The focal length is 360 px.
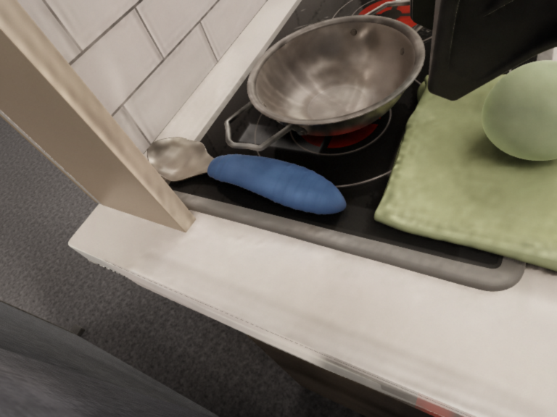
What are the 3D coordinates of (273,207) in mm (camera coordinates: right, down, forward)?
(-3, -1, 193)

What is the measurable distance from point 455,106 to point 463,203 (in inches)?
2.50

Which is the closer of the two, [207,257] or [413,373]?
[413,373]

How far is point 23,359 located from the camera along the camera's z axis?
314 millimetres

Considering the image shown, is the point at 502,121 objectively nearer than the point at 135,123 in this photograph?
Yes

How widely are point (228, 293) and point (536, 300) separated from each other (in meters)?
0.128

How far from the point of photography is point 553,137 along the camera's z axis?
0.134m

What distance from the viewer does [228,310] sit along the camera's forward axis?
0.169m

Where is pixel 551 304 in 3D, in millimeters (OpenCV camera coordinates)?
(103, 36, 136)

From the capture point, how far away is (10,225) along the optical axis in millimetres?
1290

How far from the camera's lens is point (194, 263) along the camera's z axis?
19.0cm

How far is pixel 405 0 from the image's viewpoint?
0.730ft

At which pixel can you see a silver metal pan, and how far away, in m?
[342,66], 0.237 m

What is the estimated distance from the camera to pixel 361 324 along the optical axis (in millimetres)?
150

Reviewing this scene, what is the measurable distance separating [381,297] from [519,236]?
0.193 feet

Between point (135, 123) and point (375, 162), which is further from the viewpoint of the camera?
point (135, 123)

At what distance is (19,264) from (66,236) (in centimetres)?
16.4

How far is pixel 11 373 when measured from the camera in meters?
0.249
